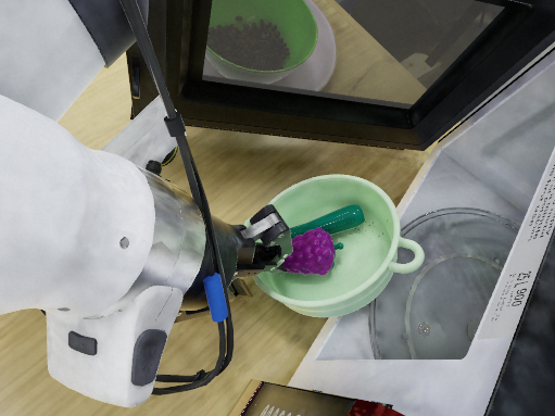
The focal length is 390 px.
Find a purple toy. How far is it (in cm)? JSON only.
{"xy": [317, 252], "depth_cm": 39.2}
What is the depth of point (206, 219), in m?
0.25
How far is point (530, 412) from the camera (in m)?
0.15
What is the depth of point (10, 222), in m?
0.13
